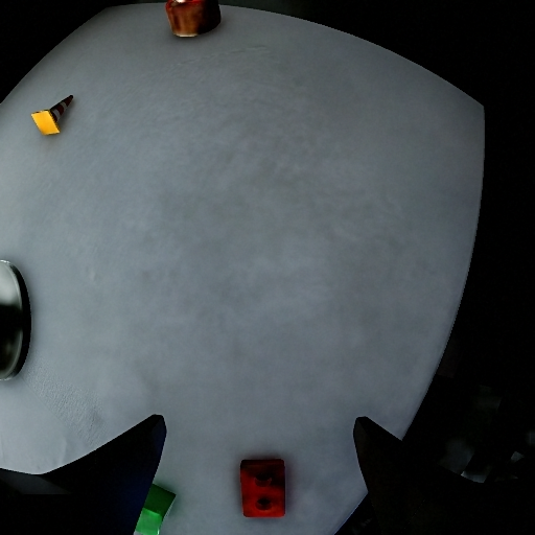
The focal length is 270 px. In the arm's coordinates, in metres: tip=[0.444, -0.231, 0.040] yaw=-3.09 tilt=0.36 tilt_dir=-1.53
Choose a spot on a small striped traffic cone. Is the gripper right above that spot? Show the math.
Small striped traffic cone: at (49, 123)
Where the gripper would land: (261, 400)
Offset right in the picture ≈ -0.199 m
Offset up in the picture ≈ 0.212 m
Picture right, in the arm's axes = (cos(yaw), sin(yaw)) = (cos(-3.09), sin(-3.09)) = (-0.999, -0.052)
Picture up, in the arm's axes = (-sin(yaw), cos(yaw)) = (0.052, -0.999)
Move = offset right * picture right + offset up * picture up = -0.199 * (-0.999, -0.052) + 0.212 * (0.052, -0.999) = (0.210, -0.201) m
Target = tip + move = (0.444, -0.231) + (0.210, -0.201) = (0.654, -0.432) m
Distance to move = sqrt(0.210^2 + (-0.201)^2) = 0.291 m
Lined up (within 0.02 m)? 0.291 >= 0.02, so no
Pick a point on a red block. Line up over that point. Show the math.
Red block: at (253, 487)
Where the gripper would land: (261, 400)
Offset right in the picture ≈ -0.005 m
Offset up in the picture ≈ -0.057 m
Picture right, in the arm's axes = (cos(yaw), sin(yaw)) = (cos(-3.09), sin(-3.09)) = (-0.999, -0.052)
Picture up, in the arm's axes = (-sin(yaw), cos(yaw)) = (0.052, -0.999)
Move = offset right * picture right + offset up * picture up = -0.005 * (-0.999, -0.052) + (-0.057) * (0.052, -0.999) = (0.002, 0.057) m
Target = tip + move = (0.444, -0.231) + (0.002, 0.057) = (0.446, -0.174) m
Distance to move = sqrt(0.002^2 + 0.057^2) = 0.057 m
Lined up already (within 0.02 m)? 0.057 >= 0.02, so no
